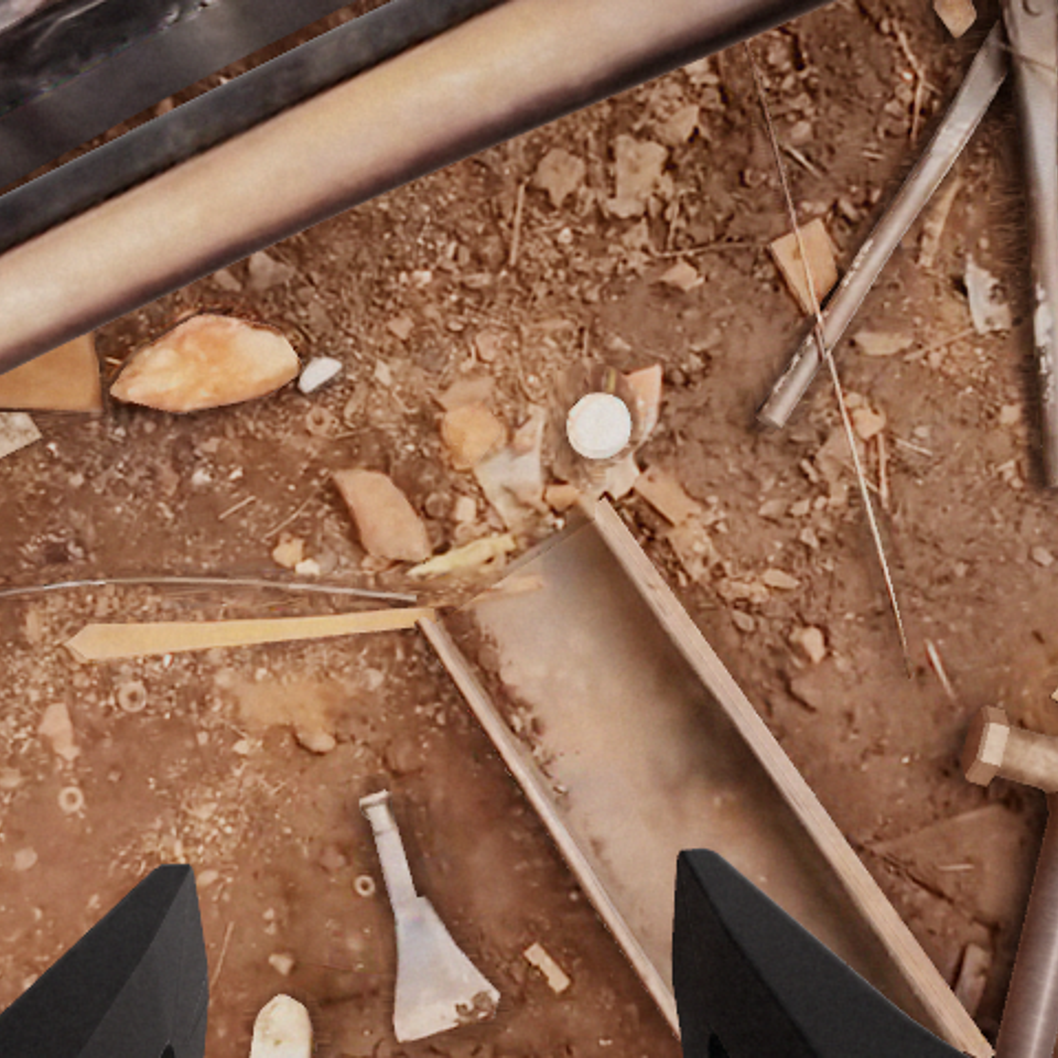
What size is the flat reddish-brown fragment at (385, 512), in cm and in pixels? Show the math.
Actual span ≈ 5.5 cm
Edges: (371, 472), (403, 559)
Apparent span = √((403 - 371)² + (559 - 472)²) = 93 px
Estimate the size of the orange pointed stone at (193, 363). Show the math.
Actual span ≈ 10.4 cm
Edges: (119, 378), (290, 345)
Apparent span = √((290 - 119)² + (378 - 345)²) = 174 px
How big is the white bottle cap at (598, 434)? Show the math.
Actual span ≈ 3.7 cm
Edges: (598, 392), (598, 457)
Apparent span = 457 - 392 = 65 px
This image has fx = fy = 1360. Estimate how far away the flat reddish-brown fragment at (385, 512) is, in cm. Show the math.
Depth = focal length · actual span / apparent span = 1360 · 5.5 / 93 = 80.4 cm
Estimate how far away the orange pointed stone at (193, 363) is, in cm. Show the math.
Depth = focal length · actual span / apparent span = 1360 · 10.4 / 174 = 81.3 cm
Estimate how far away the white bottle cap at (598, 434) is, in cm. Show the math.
Depth = focal length · actual span / apparent span = 1360 · 3.7 / 65 = 77.4 cm
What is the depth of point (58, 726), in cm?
78.5
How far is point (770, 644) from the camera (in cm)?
72.3
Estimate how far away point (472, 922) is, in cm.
72.0
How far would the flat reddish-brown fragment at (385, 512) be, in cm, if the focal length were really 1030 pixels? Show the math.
Depth = focal length · actual span / apparent span = 1030 · 5.5 / 93 = 60.9 cm
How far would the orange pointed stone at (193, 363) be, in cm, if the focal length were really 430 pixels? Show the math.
Depth = focal length · actual span / apparent span = 430 · 10.4 / 174 = 25.7 cm
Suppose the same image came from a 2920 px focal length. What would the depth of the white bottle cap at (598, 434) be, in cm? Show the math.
Depth = focal length · actual span / apparent span = 2920 · 3.7 / 65 = 166.2 cm
